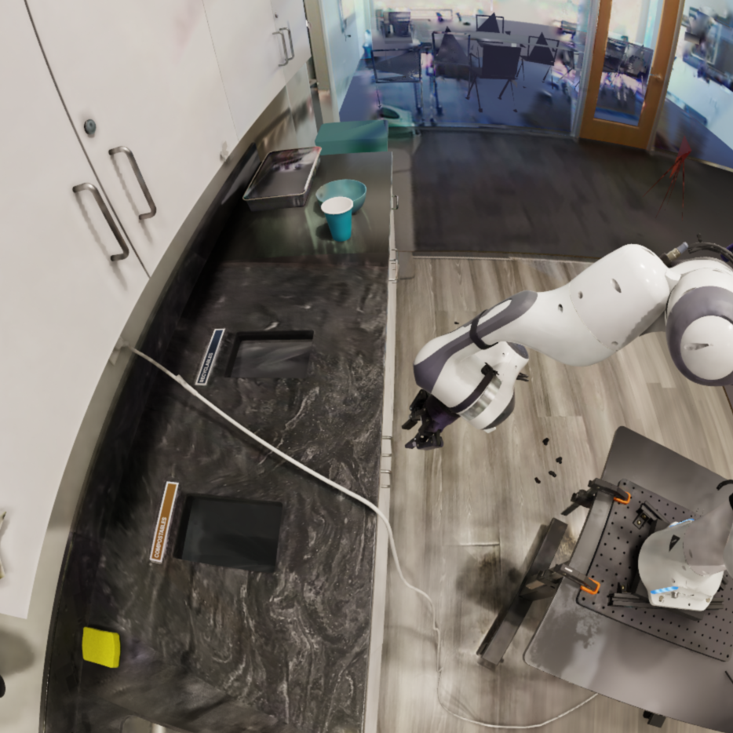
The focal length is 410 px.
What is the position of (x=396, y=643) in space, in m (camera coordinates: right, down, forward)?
(0.111, 1.012, 1.272)

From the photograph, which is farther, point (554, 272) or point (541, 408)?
point (554, 272)

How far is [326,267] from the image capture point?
45.91 inches

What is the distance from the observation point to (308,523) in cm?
74.0

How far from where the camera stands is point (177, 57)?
1.547 feet

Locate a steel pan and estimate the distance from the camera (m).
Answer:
[282, 183], 1.504 m

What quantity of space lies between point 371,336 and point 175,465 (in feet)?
1.811

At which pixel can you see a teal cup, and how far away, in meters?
[340,213], 1.126 meters

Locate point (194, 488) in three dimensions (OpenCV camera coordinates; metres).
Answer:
(-0.366, 0.258, 0.796)

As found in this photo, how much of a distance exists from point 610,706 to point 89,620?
173.9cm

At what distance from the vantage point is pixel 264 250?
124.4 centimetres

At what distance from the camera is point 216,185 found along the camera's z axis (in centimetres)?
131.0

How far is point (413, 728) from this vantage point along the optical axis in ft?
3.489

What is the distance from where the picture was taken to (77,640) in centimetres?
56.4

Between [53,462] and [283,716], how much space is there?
22.57 inches

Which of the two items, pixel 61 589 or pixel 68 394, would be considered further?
pixel 61 589

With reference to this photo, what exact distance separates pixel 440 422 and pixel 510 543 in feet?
3.164

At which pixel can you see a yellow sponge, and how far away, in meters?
(97, 640), 0.570 meters

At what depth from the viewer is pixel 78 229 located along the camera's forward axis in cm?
35.1

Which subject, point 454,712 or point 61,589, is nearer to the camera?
point 61,589
